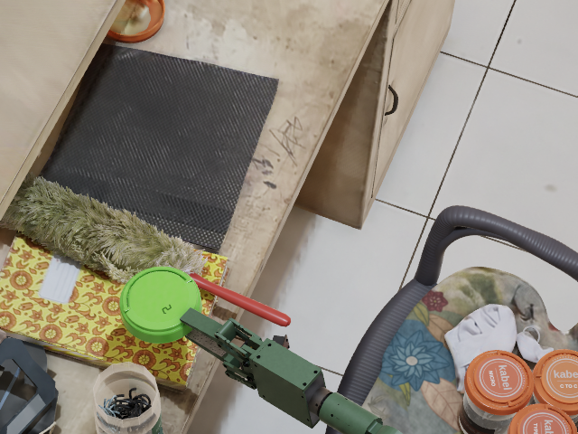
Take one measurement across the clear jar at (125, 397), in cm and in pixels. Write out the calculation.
Real span ≈ 9.1 cm
Edges: (93, 397), (159, 397)
Apparent span = 159 − 93 = 66 px
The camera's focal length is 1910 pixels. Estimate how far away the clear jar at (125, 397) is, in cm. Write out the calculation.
Distance = focal length × real span ÷ apparent span = 1910 × 9.1 ÷ 66 = 263.3 cm
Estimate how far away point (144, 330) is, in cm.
260.6
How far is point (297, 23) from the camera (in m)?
3.120
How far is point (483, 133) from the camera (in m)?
4.009
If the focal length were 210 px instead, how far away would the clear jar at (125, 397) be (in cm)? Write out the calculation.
Distance = focal length × real span ÷ apparent span = 210 × 9.1 ÷ 66 = 29.0 cm
